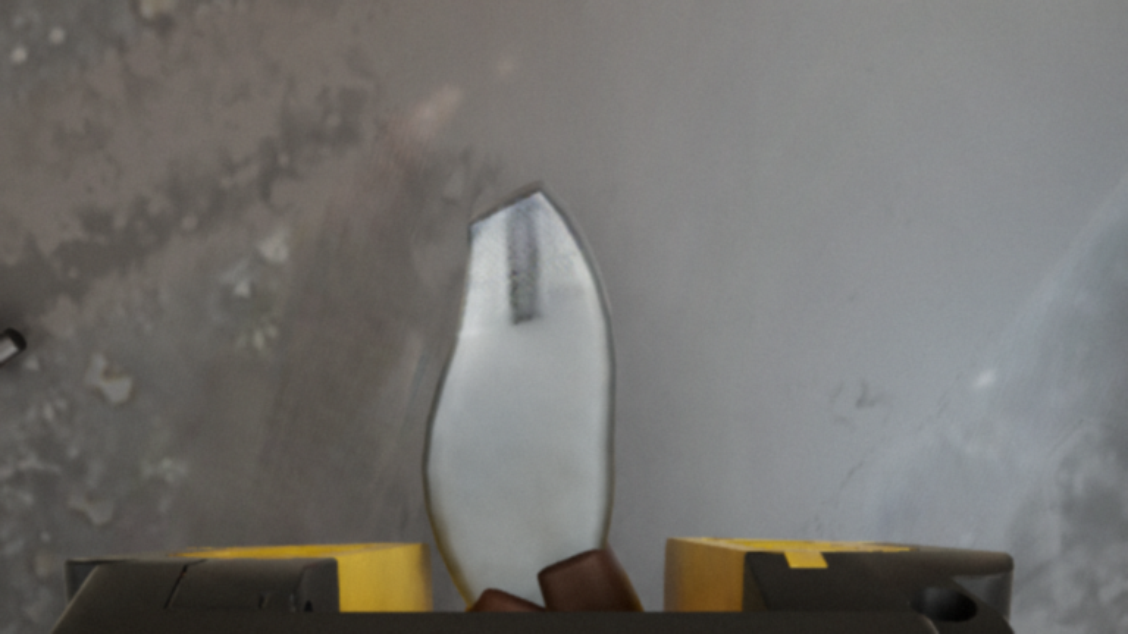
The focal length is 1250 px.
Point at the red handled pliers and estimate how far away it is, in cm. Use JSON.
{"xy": [533, 526], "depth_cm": 16.5}
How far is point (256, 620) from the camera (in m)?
0.097
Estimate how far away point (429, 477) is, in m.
0.164
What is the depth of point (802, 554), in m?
0.120
